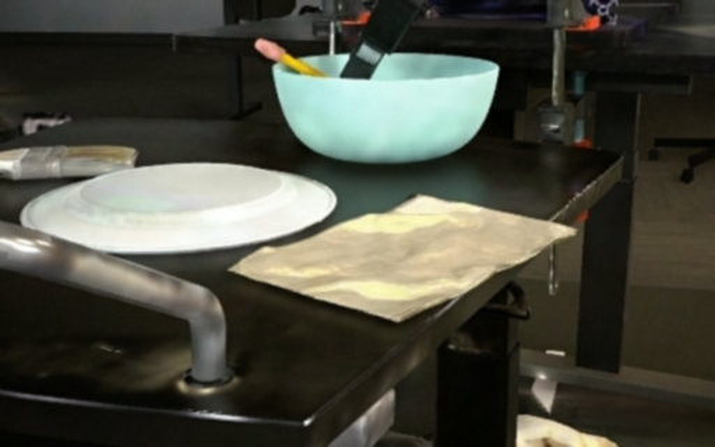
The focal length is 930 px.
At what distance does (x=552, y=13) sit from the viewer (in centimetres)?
74.2

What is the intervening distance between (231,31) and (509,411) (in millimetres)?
495

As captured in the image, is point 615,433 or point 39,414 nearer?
point 39,414

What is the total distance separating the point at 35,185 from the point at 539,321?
1.710m

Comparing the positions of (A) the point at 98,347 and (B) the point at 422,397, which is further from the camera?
(B) the point at 422,397

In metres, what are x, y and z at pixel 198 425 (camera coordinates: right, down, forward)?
(-0.055, 0.070, 0.323)

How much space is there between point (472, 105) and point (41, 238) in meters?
0.442

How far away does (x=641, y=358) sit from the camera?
1996 mm

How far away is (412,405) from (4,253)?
1.600 meters

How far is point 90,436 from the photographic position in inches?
13.17

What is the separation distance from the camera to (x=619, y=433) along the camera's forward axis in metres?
1.689

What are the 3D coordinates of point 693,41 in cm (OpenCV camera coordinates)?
(30.2, -16.4, 83.1)

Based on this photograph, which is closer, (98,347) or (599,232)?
(98,347)

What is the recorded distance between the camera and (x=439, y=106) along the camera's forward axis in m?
0.637

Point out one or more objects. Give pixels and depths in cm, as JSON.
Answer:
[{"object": "paint brush", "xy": [37, 159], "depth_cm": 64.4}, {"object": "yellow pencil", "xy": [289, 60], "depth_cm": 72.0}, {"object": "crumpled paper towel", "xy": [370, 278], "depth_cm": 43.0}, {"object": "teal bowl", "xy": [453, 106], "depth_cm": 64.3}, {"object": "white plate", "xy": [162, 206], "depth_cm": 52.8}]

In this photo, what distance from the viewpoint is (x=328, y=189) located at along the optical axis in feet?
1.966

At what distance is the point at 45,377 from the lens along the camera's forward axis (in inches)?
13.71

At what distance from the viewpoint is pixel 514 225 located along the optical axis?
51.6 centimetres
